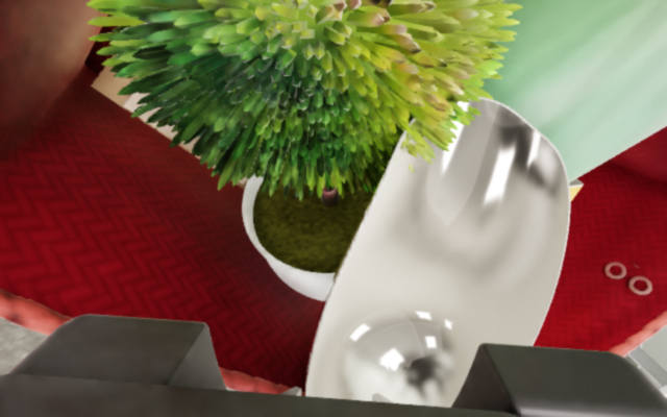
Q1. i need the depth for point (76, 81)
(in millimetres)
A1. About 196 millimetres.

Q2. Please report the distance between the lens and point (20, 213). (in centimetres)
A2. About 12.6 centimetres from the camera.

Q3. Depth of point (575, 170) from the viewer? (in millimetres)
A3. 140 millimetres from the camera.

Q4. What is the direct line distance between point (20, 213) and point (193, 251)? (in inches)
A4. 2.9 inches

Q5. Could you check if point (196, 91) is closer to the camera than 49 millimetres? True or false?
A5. false

